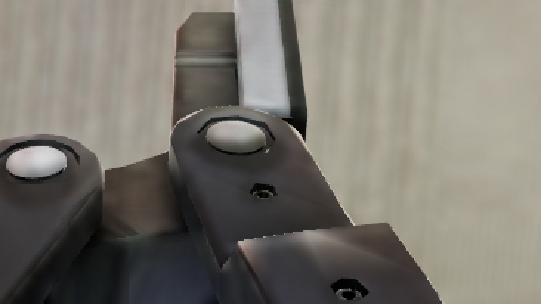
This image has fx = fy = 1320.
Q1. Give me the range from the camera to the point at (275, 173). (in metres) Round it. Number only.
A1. 0.12

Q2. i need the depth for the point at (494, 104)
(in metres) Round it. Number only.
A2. 0.41

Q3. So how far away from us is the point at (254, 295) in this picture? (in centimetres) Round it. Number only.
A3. 10

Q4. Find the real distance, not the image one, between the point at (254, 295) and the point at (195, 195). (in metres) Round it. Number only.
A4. 0.02

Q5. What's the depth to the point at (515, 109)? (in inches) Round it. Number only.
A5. 16

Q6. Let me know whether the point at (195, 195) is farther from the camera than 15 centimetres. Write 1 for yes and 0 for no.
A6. 0

